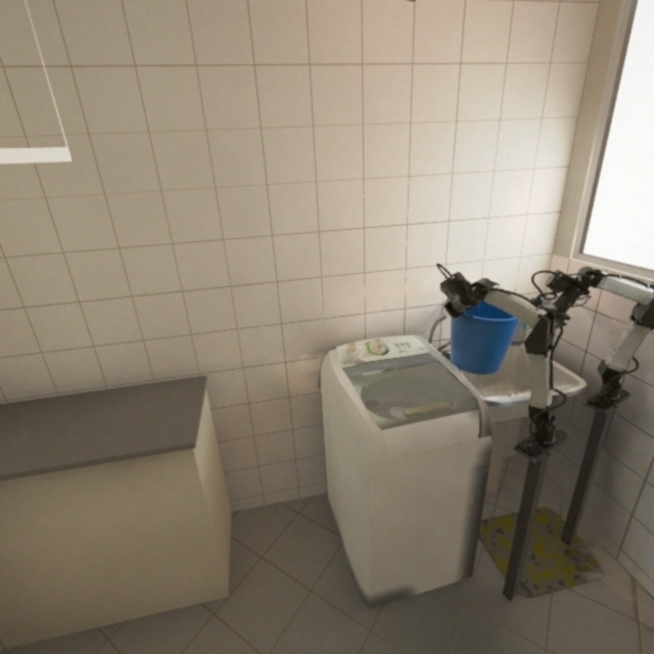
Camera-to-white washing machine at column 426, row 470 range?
1.38 meters
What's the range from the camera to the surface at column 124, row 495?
1.39 meters
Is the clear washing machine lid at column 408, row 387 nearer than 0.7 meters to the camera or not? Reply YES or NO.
NO
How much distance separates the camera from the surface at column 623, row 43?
1.46 meters
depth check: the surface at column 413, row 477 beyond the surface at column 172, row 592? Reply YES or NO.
NO
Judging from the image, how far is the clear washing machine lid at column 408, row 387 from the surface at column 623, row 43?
1.59 meters
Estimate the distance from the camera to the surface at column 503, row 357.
1.54 meters
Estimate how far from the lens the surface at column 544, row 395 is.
1.24 meters
